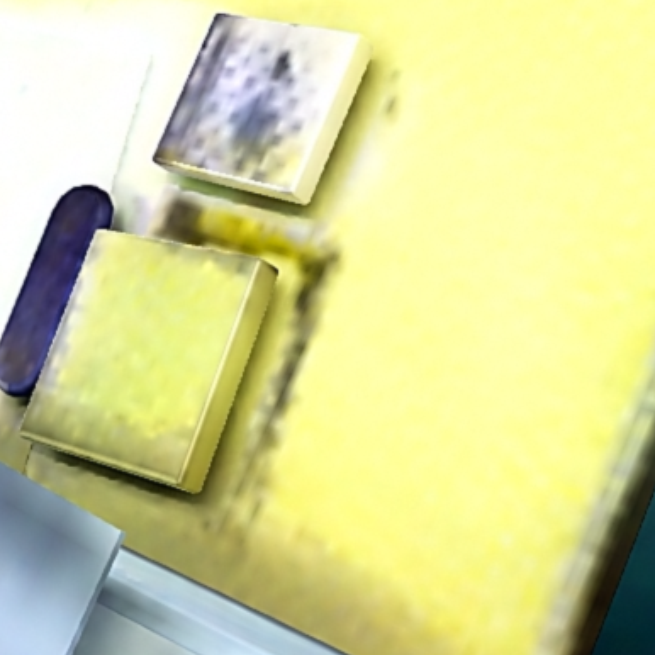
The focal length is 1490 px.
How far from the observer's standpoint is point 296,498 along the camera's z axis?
153 mm

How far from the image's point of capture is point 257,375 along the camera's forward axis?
0.530 feet

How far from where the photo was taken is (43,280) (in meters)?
0.18

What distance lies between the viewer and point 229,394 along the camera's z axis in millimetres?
159

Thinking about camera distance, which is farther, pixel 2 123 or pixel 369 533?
pixel 2 123

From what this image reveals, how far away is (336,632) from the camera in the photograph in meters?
0.15

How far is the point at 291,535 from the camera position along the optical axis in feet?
0.50

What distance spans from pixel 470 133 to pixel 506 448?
36mm

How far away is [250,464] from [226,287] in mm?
19

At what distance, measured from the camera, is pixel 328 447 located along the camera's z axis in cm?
15.3

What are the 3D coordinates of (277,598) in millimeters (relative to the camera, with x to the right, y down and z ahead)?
(-5, 27, 151)

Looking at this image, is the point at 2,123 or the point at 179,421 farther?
the point at 2,123

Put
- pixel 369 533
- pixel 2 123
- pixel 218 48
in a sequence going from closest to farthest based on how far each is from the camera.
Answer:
pixel 369 533 → pixel 218 48 → pixel 2 123

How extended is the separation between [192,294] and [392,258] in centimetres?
2.3

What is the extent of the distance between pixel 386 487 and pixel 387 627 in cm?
1.4

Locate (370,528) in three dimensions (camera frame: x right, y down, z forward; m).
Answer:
(0.004, 0.020, 0.147)

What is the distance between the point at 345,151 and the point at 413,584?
0.05 metres

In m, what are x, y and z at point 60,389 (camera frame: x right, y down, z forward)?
(-0.030, 0.007, 0.169)

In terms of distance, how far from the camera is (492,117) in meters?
0.16

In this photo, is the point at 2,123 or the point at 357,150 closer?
the point at 357,150

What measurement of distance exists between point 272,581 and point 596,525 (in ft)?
0.12

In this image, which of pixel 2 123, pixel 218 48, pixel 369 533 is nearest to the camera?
pixel 369 533

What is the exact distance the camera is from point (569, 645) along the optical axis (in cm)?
13.2
